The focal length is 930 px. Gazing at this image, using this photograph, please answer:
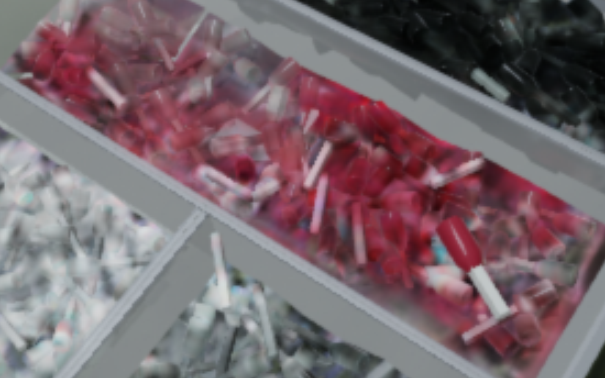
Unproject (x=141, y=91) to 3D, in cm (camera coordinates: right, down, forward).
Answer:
(-2.7, -1.6, 15.4)

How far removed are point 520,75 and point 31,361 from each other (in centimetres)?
8.4

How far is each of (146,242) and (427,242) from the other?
0.041 metres

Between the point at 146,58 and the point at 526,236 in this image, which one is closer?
the point at 526,236

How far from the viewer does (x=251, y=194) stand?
0.135 meters

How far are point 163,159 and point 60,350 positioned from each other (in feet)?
0.107

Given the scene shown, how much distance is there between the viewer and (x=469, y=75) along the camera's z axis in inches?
5.77

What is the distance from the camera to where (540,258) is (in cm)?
13.4

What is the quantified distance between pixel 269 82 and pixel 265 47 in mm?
10

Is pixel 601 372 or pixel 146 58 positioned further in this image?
pixel 146 58

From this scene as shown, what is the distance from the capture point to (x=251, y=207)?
0.453 ft

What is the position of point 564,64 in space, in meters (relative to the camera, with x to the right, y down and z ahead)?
(0.042, -0.020, 0.148)

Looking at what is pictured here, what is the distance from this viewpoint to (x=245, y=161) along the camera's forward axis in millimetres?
142

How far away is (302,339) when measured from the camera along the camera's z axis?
13.0cm

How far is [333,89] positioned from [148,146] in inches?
1.23

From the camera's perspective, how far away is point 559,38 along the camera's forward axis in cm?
15.2

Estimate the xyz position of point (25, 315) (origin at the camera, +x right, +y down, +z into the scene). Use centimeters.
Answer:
(-4.1, 1.9, 13.7)

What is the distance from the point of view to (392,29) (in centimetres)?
15.2

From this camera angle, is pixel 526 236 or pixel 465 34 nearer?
pixel 526 236

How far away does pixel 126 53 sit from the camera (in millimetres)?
158
